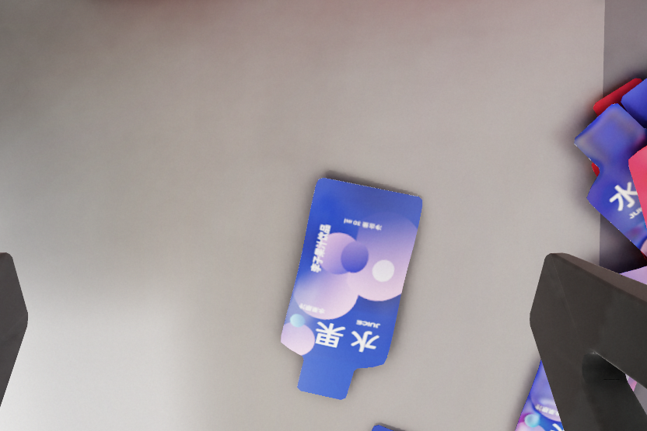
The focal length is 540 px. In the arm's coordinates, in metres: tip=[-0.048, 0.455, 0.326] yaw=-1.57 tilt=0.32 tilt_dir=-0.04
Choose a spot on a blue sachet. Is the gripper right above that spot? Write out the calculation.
Blue sachet: pixel (340, 235)
Where the gripper would land: (276, 134)
Offset right in the picture: about 0.038 m
Offset up in the picture: about -0.059 m
Picture right, in the arm's axes = (cos(yaw), sin(yaw)) = (cos(-1.57), sin(-1.57)) = (0.001, -1.000)
Picture up, in the arm's axes = (-sin(yaw), cos(yaw)) = (1.000, 0.001)
Move = offset right * picture right + offset up * picture up = 0.038 * (0.001, -1.000) + (-0.059) * (1.000, 0.001) = (-0.059, -0.038) m
Target = tip + move = (-0.048, 0.455) + (-0.059, -0.038) = (-0.107, 0.417) m
Distance to move = sqrt((-0.059)^2 + (-0.038)^2) = 0.070 m
Lined up (within 0.02 m)? 0.070 >= 0.02, so no
